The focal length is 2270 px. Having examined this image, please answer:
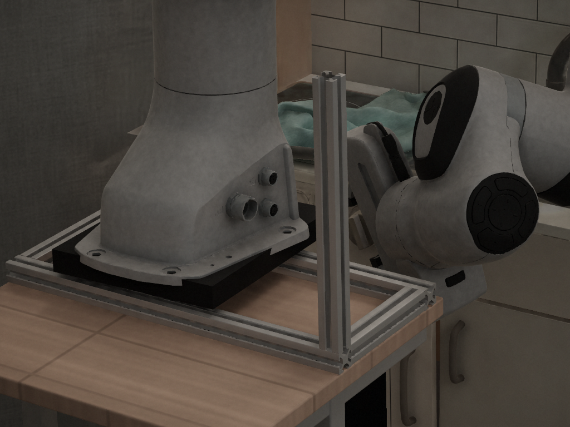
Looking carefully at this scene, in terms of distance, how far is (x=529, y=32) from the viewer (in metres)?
2.408

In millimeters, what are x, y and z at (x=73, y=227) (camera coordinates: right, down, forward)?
(-199, 13, 2134)

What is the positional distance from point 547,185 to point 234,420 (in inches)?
15.97

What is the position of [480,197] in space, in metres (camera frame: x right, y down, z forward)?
(0.168, -0.014, 1.956)

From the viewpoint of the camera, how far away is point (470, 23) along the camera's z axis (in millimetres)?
2444

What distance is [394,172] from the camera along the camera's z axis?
2.116 m

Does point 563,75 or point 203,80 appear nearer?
point 203,80

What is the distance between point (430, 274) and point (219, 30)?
12.32 inches

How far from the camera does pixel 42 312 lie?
201.3 cm

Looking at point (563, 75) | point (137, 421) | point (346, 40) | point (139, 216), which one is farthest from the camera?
point (346, 40)

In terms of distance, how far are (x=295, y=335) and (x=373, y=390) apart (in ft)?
1.395

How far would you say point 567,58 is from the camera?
230.8 cm

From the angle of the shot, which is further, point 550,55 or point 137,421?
point 550,55

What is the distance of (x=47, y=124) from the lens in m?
2.601

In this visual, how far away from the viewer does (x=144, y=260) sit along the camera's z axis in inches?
78.03

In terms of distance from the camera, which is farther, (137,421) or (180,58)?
(180,58)

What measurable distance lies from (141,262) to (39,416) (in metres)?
0.217

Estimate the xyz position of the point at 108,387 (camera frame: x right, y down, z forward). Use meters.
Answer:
(-0.146, 0.145, 1.879)

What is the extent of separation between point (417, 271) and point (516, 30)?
43.2cm

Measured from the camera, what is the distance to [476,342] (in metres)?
2.243

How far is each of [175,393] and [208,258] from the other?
164 millimetres

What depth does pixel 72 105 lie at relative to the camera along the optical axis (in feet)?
8.549

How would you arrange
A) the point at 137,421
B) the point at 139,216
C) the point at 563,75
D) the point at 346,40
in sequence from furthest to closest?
the point at 346,40 > the point at 563,75 > the point at 139,216 > the point at 137,421
